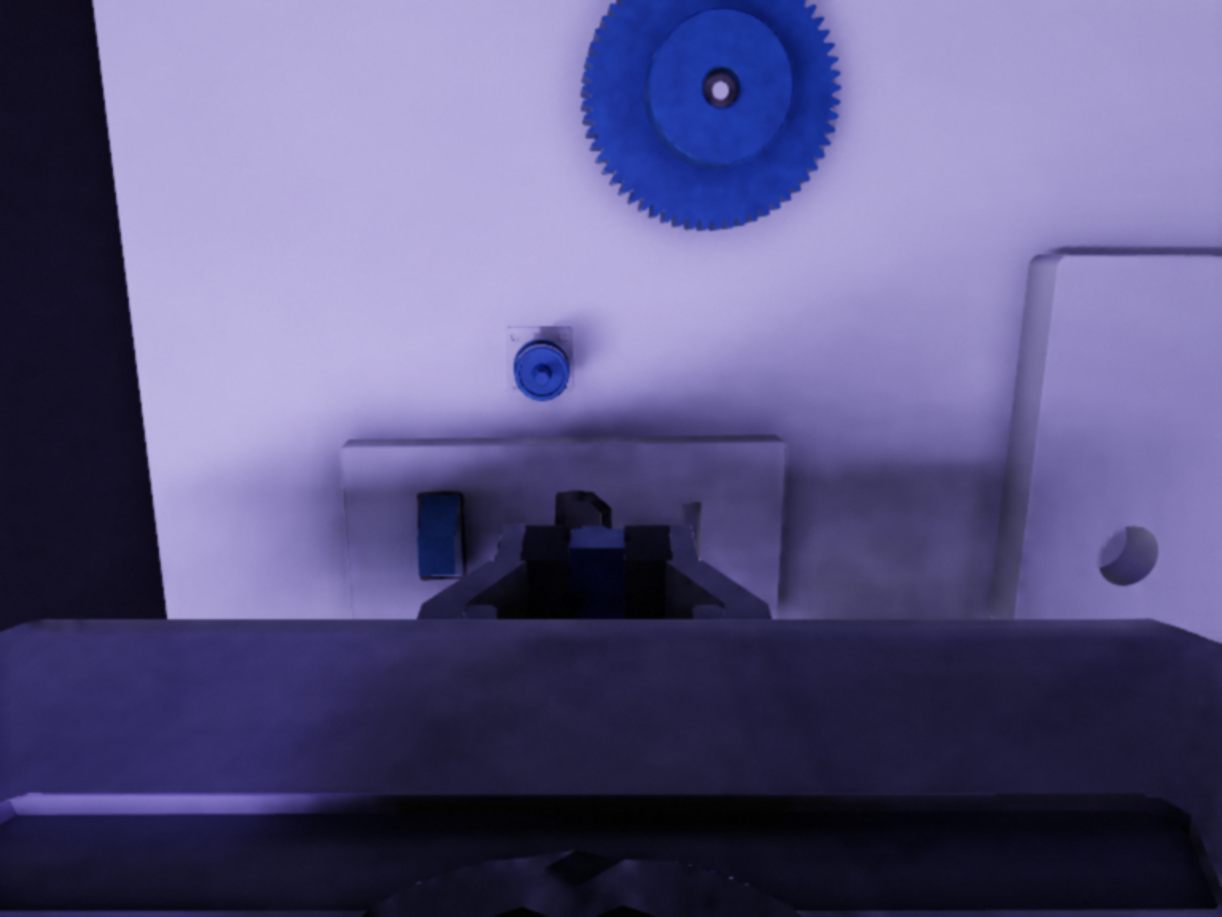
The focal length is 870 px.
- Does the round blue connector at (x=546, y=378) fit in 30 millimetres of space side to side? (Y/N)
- Y
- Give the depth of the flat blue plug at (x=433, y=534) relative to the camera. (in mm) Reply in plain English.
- The distance between the lens and the flat blue plug at (x=433, y=534) is 211 millimetres.
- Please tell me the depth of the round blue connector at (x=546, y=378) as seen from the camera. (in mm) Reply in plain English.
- The round blue connector at (x=546, y=378) has a depth from the camera of 194 millimetres.
